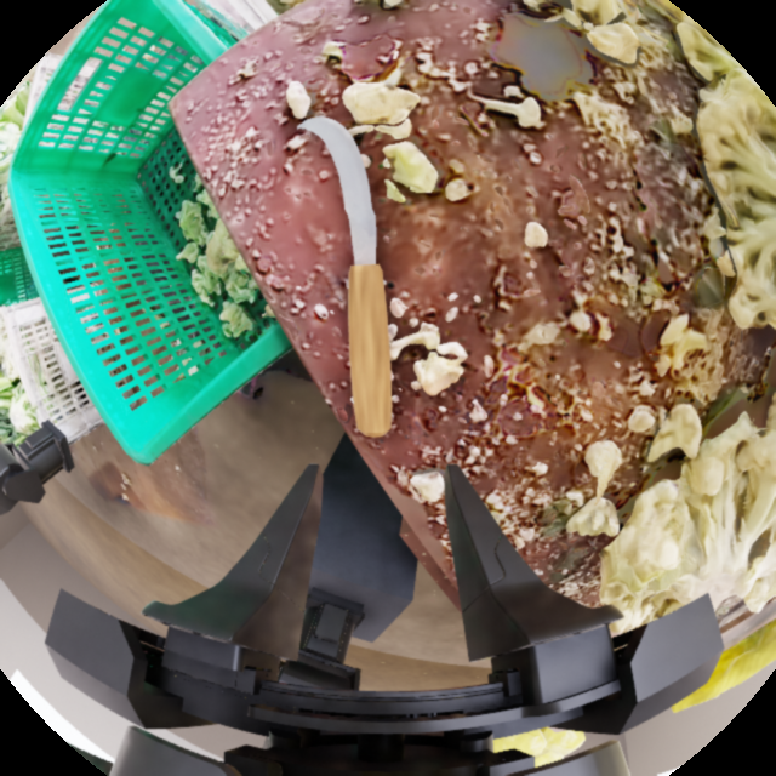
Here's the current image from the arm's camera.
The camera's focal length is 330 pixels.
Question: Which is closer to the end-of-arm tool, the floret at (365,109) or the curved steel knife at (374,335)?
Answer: curved steel knife

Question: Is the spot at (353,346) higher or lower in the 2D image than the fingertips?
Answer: Higher

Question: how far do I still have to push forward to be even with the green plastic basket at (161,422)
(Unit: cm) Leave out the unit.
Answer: 16.1

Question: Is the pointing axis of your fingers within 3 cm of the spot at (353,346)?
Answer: Yes

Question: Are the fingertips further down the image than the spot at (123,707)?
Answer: No

